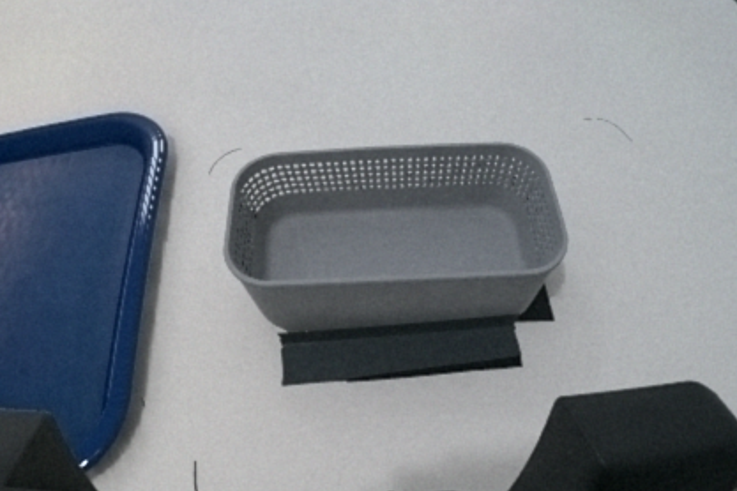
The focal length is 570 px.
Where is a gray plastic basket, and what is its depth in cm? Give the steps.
Location: (449, 304)
Opposite edges: (231, 272), (567, 252)
Span in pixels = sqrt((567 - 231)^2 + (272 - 252)^2) = 337 px
True span: about 18.9 cm
Depth = focal length * true span / span in pixels = 570 * 18.9 / 337 = 32.0 cm
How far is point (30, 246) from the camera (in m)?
0.408
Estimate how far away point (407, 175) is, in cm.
35.0
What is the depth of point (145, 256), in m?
0.367
